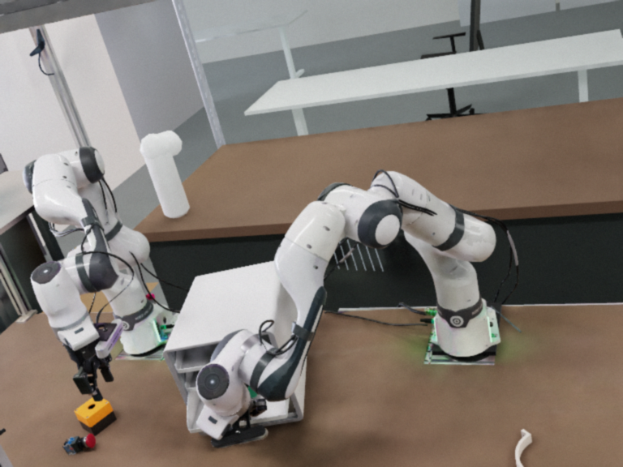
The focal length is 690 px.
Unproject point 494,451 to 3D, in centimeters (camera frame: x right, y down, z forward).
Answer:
(41.1, 48.9, 153.9)

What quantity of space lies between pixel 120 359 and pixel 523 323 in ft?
4.166

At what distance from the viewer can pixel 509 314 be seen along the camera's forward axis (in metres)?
1.968

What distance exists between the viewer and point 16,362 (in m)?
2.373

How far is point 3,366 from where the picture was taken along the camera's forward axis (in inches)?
93.28

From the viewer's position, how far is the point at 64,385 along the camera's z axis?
2175 millimetres

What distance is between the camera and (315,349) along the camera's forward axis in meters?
2.035

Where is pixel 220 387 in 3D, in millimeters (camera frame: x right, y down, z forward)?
(-182, 308, 1366)

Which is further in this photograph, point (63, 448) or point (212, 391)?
point (63, 448)

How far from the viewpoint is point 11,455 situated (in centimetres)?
192.3

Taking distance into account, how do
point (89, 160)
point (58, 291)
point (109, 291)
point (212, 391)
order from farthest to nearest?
point (109, 291)
point (89, 160)
point (58, 291)
point (212, 391)

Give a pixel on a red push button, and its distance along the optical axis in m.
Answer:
[73, 448], 1.854 m

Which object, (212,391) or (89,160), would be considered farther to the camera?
(89,160)

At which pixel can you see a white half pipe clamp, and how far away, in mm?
(520, 447), 1506 mm

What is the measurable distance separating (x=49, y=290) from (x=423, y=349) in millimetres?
1001

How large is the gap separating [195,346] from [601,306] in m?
1.118

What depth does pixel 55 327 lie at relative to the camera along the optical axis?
156.0 centimetres

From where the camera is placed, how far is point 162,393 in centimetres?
201.7

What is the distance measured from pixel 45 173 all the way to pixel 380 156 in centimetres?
188.6
